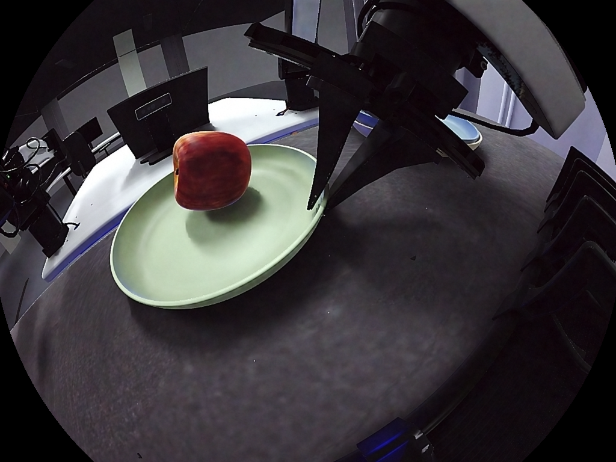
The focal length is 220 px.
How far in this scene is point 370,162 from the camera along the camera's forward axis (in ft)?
0.37

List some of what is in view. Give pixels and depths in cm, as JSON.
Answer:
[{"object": "red apple", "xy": [212, 186], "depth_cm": 14.6}]

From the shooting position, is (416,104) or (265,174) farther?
(265,174)

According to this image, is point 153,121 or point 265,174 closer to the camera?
point 265,174

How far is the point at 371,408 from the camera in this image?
7.2cm

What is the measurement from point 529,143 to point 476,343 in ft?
1.70

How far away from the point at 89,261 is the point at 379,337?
0.30 m

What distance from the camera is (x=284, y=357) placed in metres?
0.10

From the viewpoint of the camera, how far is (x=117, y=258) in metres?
0.12

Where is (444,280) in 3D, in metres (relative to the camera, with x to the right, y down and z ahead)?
(0.084, 0.030, 0.113)

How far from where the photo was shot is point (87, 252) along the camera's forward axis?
0.576 feet

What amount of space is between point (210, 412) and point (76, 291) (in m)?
0.21

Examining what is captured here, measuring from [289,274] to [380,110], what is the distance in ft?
0.35

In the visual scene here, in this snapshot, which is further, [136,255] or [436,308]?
[136,255]

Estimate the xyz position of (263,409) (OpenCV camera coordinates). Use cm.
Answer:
(-2.1, 8.4, 7.6)

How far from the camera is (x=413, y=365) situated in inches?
3.26

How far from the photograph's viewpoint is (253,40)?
0.09m

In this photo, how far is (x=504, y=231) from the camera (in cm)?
12.9
